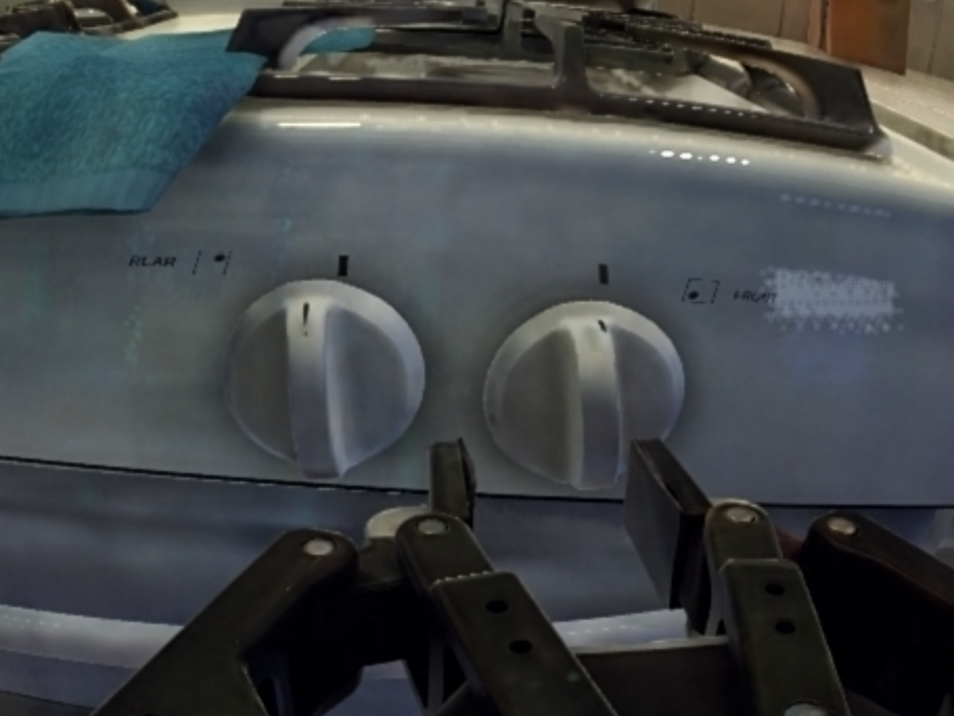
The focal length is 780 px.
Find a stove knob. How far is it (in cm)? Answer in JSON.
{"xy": [572, 369], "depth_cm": 20.1}
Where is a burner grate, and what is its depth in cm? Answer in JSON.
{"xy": [846, 107], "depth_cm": 24.7}
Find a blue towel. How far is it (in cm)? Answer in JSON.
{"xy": [63, 107], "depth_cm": 18.9}
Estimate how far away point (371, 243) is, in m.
0.22
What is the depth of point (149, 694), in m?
0.09
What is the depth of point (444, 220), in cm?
21.6
